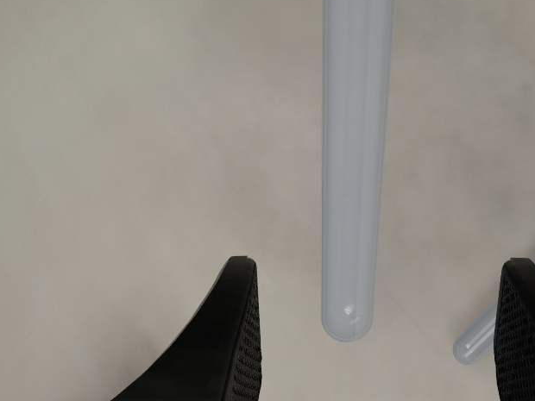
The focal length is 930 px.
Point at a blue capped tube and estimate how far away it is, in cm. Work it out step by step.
Location: (355, 178)
Endpoints: (321, 135), (386, 139)
Size in pixels = √((386 − 321)² + (139 − 135)²) = 65 px
True size ≈ 1.2 cm
Depth = focal length × true size ÷ size in pixels = 930 × 1.2 ÷ 65 = 17.2 cm
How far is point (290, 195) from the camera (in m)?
0.453
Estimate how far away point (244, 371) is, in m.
0.151
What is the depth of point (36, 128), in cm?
59.0
